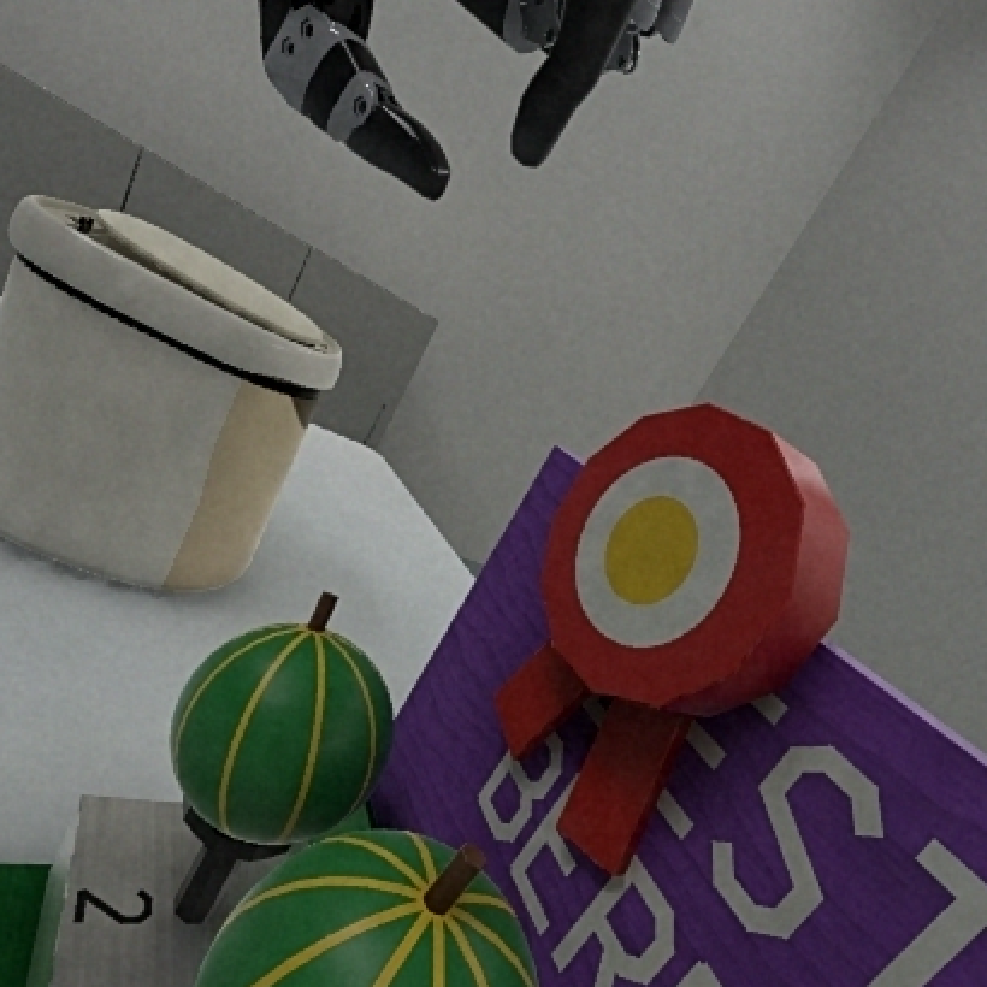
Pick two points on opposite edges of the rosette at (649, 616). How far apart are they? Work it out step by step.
Physical span ≈ 3.8 cm
Edge pixels: (549, 532), (750, 700)
Apparent span = √((750 - 549)² + (700 - 532)²) = 262 px
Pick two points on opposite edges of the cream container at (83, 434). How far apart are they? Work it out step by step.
Physical span ≈ 14.4 cm
Edge pixels: (52, 558), (197, 247)
Apparent span = √((197 - 52)² + (558 - 247)²) = 343 px
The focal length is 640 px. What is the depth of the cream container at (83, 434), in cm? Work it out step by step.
Distance = focal length · physical span / apparent span = 640 · 14.4 / 343 = 26.9 cm
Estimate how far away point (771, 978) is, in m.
0.071
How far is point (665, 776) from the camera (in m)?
0.088
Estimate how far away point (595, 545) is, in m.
0.093
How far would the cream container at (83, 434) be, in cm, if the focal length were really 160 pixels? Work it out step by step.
Distance = focal length · physical span / apparent span = 160 · 14.4 / 343 = 6.7 cm
